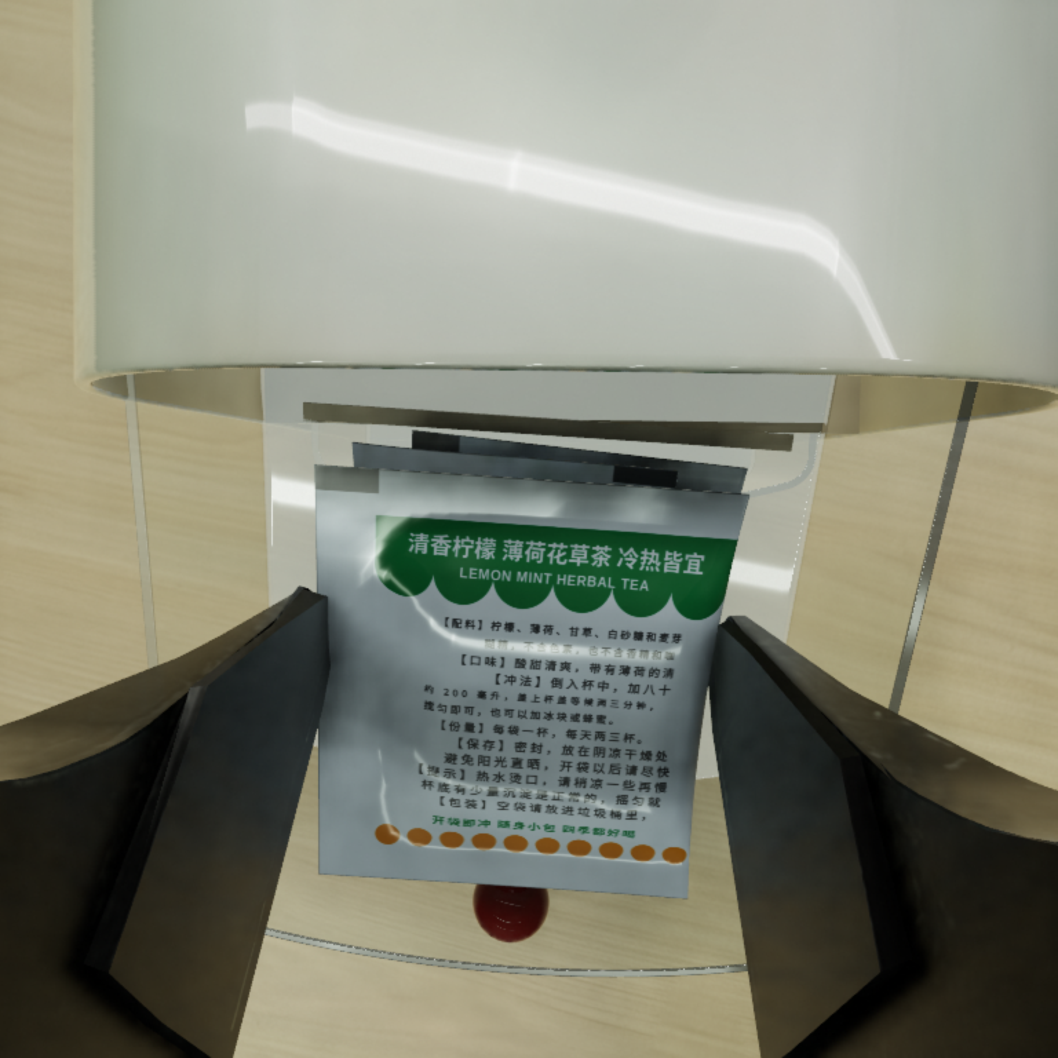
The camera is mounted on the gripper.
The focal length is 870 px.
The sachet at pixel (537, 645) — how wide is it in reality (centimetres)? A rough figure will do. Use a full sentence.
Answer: The real-world width of the sachet at pixel (537, 645) is close to 6 cm.
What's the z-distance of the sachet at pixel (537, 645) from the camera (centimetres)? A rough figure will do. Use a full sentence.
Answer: Relative to the camera, the sachet at pixel (537, 645) sits at a depth of 14 cm.
